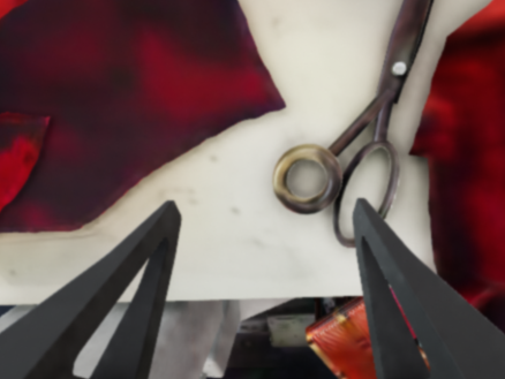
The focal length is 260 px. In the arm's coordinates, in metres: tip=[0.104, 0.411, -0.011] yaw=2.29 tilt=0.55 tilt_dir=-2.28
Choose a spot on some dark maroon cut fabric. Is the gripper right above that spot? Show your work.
Dark maroon cut fabric: at (143, 66)
Spot straight below the gripper: (281, 166)
Error right in the picture ≈ -0.104 m
Error up in the picture ≈ 0.071 m
Picture right, in the arm's axes = (cos(yaw), sin(yaw)) = (cos(2.29), sin(2.29)) = (-0.659, 0.752)
Picture up, in the arm's axes = (-sin(yaw), cos(yaw)) = (-0.752, -0.659)
Move = error right × picture right + error up × picture up = -0.104 × (-0.659, 0.752) + 0.071 × (-0.752, -0.659) = (0.015, -0.125) m
Target = tip + move = (0.104, 0.411) + (0.015, -0.125) = (0.119, 0.286) m
Distance to move = √(0.015² + (-0.125)²) = 0.126 m
Lined up (within 0.02 m)? 0.126 ≥ 0.02, so no
